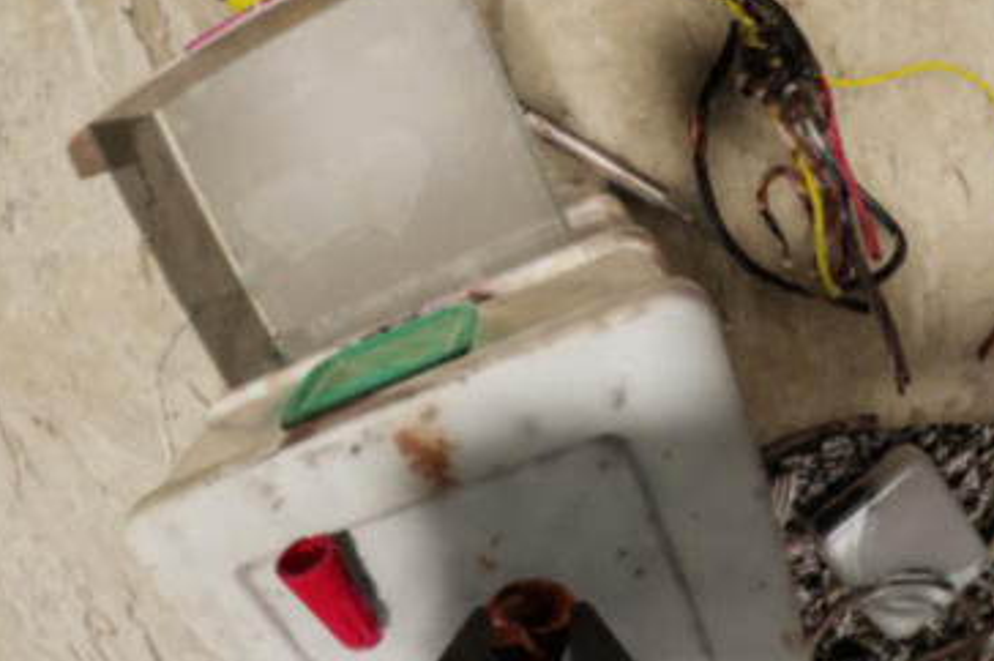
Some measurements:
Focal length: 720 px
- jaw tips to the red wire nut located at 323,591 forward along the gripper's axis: 1.4 centimetres
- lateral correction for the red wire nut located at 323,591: left
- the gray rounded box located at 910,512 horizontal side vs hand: right
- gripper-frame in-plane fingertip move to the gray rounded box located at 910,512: 16.6 centimetres to the right, 7.6 centimetres down
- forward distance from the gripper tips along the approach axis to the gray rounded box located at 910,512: 13.9 centimetres
